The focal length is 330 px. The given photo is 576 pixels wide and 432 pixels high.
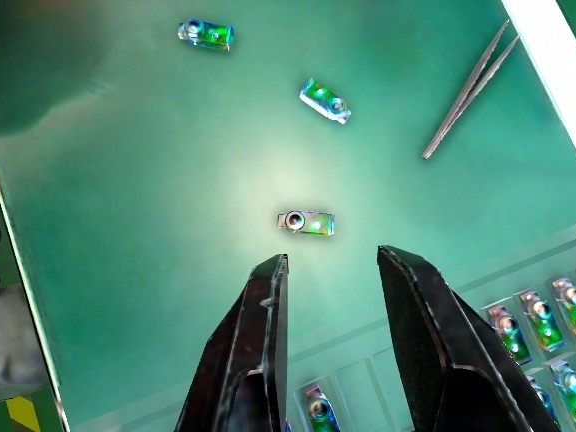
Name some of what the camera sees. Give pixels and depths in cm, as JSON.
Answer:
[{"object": "optical module", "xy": [199, 30], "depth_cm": 20.5}, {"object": "tweezers", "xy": [457, 109], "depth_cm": 21.1}]

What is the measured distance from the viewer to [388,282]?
0.089m

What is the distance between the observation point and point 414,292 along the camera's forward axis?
6.8 centimetres

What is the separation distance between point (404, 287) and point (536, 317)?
176 mm

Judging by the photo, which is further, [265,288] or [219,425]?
[265,288]

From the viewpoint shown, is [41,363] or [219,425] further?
[41,363]

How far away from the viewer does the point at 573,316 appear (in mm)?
197

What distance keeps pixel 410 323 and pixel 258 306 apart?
0.106ft

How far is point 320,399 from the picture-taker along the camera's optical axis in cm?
17.6

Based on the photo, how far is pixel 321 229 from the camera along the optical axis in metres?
0.194

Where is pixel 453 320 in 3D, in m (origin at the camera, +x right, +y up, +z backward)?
(0.030, -0.019, -0.060)

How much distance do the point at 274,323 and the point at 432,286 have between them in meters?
0.033

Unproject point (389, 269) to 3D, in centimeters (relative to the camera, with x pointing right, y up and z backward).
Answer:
(2.7, -1.4, -8.8)

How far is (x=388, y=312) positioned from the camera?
3.58 inches

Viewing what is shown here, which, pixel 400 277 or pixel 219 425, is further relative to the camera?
pixel 400 277

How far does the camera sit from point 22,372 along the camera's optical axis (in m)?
0.266

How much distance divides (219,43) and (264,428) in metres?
0.210

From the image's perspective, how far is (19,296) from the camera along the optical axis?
0.282 metres
